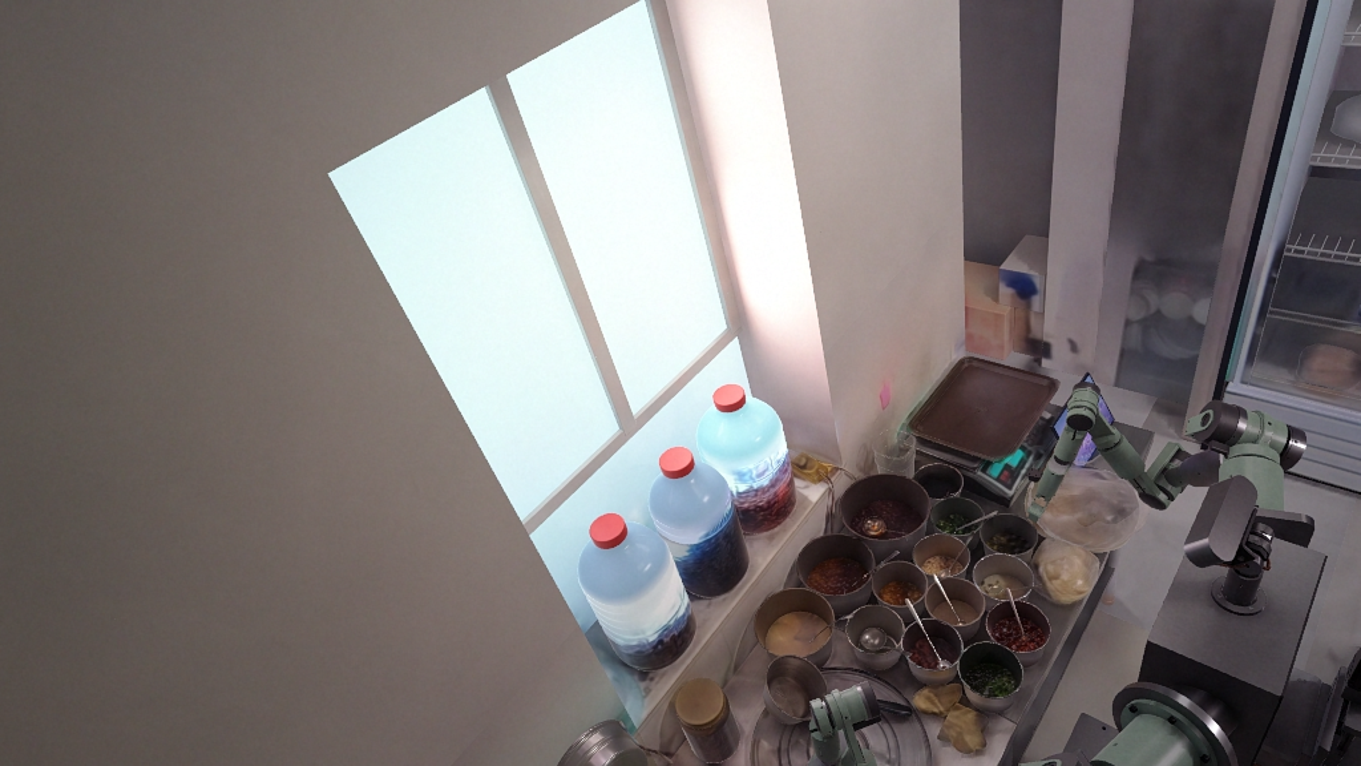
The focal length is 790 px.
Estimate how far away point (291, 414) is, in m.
0.93
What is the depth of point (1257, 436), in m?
1.41
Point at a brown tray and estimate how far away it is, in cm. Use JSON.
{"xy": [978, 416], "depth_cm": 227.5}
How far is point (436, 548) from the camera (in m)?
1.15
